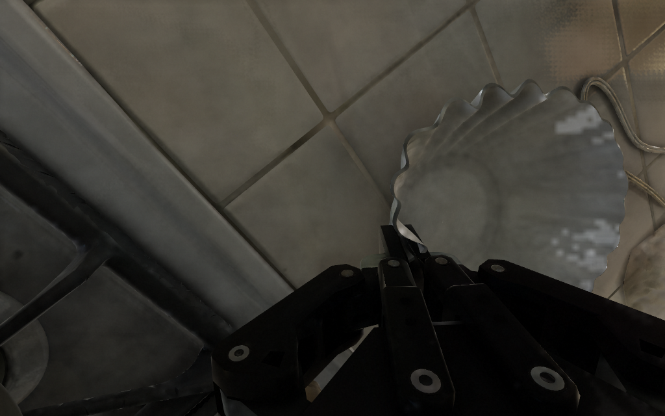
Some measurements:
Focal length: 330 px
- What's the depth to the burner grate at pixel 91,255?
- 0.158 metres
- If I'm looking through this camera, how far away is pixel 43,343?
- 0.205 metres
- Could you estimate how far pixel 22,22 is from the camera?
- 0.135 metres
